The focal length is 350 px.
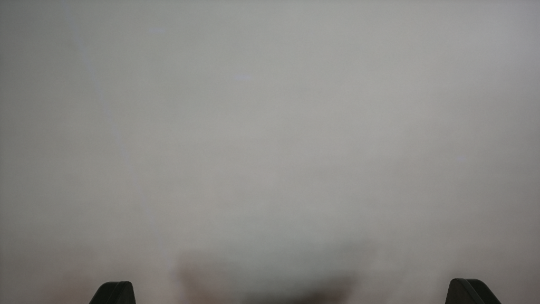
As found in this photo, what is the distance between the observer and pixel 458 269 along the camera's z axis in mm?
105

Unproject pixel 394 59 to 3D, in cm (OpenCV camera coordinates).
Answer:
(2.6, -2.0, 7.4)

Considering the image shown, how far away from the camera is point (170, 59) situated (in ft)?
0.242

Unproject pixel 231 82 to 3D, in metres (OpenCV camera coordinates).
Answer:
(-0.008, -0.015, 0.076)

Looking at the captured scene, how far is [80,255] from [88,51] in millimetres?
61

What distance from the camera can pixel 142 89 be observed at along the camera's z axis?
77 mm

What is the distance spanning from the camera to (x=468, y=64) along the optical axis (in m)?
0.074

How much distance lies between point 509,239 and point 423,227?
0.026 metres

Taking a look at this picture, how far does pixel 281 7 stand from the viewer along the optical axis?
0.226 feet

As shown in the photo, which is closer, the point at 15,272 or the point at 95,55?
the point at 95,55

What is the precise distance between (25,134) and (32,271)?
48mm

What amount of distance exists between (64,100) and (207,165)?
35mm

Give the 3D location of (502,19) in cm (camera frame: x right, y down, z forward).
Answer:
(4.7, -2.7, 7.0)

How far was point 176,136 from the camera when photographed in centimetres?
8.3

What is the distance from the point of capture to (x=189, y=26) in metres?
0.070

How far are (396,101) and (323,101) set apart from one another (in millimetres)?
17

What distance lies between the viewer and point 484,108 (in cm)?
7.9

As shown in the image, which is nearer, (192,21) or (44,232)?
(192,21)

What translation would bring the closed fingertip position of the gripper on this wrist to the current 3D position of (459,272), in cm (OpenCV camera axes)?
(5.2, 0.2, 1.2)

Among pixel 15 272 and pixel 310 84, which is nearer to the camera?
pixel 310 84

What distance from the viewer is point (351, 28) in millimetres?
71

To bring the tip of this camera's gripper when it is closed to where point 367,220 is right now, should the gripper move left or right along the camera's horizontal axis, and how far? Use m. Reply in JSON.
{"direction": "right", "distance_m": 0.022}

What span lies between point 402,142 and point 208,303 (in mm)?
78

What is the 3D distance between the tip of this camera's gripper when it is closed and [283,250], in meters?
0.010
